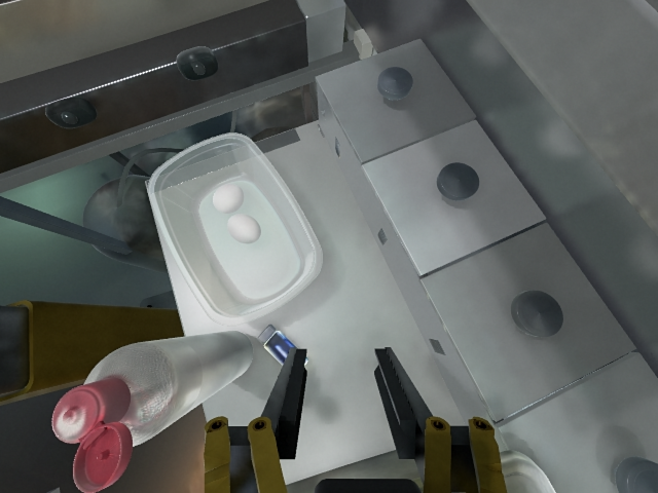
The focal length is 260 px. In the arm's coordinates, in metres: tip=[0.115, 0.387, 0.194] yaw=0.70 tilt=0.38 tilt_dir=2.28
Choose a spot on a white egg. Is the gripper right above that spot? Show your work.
White egg: at (227, 201)
Going straight down, the gripper lands at: (335, 339)
Offset right in the picture ≈ -0.159 m
Offset up in the picture ≈ 0.196 m
Picture right, in the arm's axes = (cos(yaw), sin(yaw)) = (cos(0.70), sin(0.70)) = (0.765, 0.644)
Picture up, in the arm's axes = (-sin(yaw), cos(yaw)) = (-0.644, 0.765)
Move = offset right · picture right + offset up · picture up = -0.159 · (0.765, 0.644) + 0.196 · (-0.644, 0.765) = (-0.248, 0.048) m
New position = tip + move = (0.115, 0.387) + (-0.248, 0.048) = (-0.133, 0.435) m
Distance to move = √((-0.248)² + 0.048²) = 0.253 m
Lined up (within 0.02 m)? 0.253 ≥ 0.02, so no
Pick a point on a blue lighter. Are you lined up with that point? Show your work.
Blue lighter: at (276, 342)
Going straight down, the gripper lands at: (335, 339)
Offset right in the picture ≈ -0.082 m
Offset up in the picture ≈ -0.003 m
Picture right, in the arm's axes = (cos(yaw), sin(yaw)) = (cos(0.70), sin(0.70)) = (0.765, 0.644)
Picture up, in the arm's axes = (-sin(yaw), cos(yaw)) = (-0.644, 0.765)
Move = offset right · picture right + offset up · picture up = -0.082 · (0.765, 0.644) + (-0.003) · (-0.644, 0.765) = (-0.061, -0.055) m
New position = tip + move = (0.115, 0.387) + (-0.061, -0.055) = (0.054, 0.332) m
Distance to move = √((-0.061)² + (-0.055)²) = 0.082 m
Lined up (within 0.02 m)? 0.082 ≥ 0.02, so no
